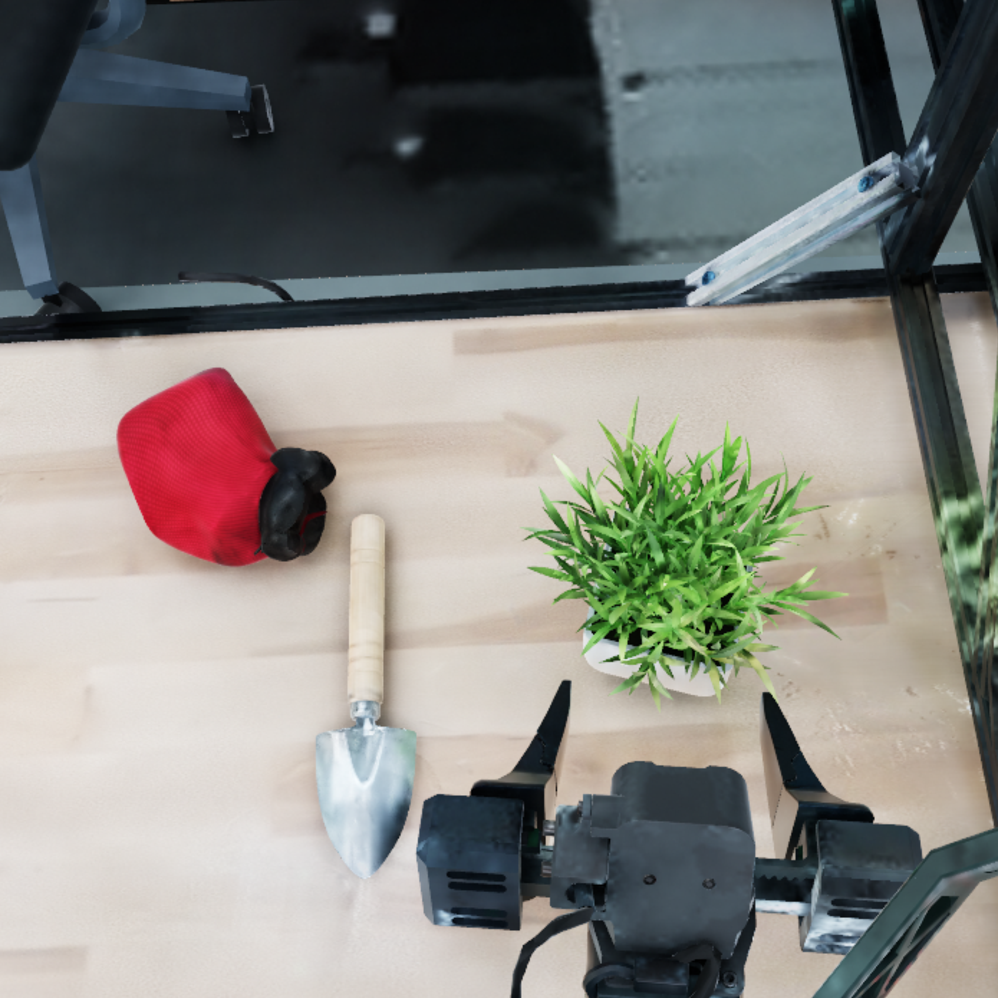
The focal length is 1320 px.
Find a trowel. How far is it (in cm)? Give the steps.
Position in the image: (375, 781)
Edges: (366, 514), (366, 878)
Apparent size = 878 - 514 = 364 px
Real size ~ 17.3 cm
Depth = focal length * real size / apparent size = 1320 * 17.3 / 364 = 62.7 cm
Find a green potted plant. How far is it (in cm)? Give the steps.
Position in the image: (668, 577)
Edges: (626, 447), (777, 701)
Apparent size = sqrt((777 - 626)**2 + (701 - 447)**2) = 295 px
Real size ~ 12.4 cm
Depth = focal length * real size / apparent size = 1320 * 12.4 / 295 = 55.5 cm
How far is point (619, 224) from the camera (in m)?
1.809
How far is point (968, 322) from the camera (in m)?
0.706
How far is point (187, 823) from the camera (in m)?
0.608
